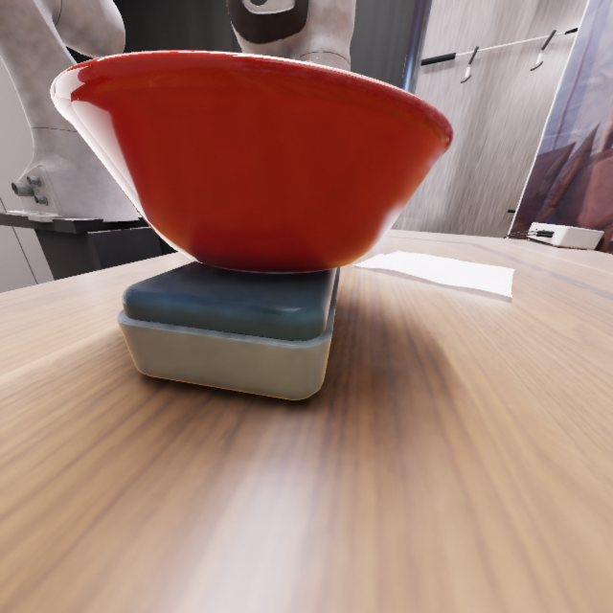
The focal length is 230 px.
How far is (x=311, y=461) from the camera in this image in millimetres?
67

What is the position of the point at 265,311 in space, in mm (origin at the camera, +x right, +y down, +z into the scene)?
(-13, 2, 74)

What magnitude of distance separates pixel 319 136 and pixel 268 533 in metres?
0.095

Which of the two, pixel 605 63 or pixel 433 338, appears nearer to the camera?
pixel 433 338

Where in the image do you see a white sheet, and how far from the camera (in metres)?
(432,266), 0.293 metres

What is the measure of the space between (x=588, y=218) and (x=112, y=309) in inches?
36.88

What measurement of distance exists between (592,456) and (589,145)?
0.932 m

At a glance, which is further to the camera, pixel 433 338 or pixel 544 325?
pixel 544 325

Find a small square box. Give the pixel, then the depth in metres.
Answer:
(213,348), 0.078 metres

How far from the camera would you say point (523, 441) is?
0.251 feet

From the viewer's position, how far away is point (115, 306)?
5.89 inches

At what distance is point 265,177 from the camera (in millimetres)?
66

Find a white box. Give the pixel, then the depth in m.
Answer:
(593, 237), 0.524 m

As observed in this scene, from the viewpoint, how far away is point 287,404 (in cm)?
8.5

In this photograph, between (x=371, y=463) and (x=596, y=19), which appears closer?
(x=371, y=463)

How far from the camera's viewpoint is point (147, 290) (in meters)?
0.081

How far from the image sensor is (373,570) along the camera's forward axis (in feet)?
0.156

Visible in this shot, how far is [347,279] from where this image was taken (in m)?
0.232

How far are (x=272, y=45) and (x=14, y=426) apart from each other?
48.5 cm

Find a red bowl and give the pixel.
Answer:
[230, 148]

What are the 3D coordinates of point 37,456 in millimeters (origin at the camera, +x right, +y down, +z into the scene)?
(-74, 41, 64)
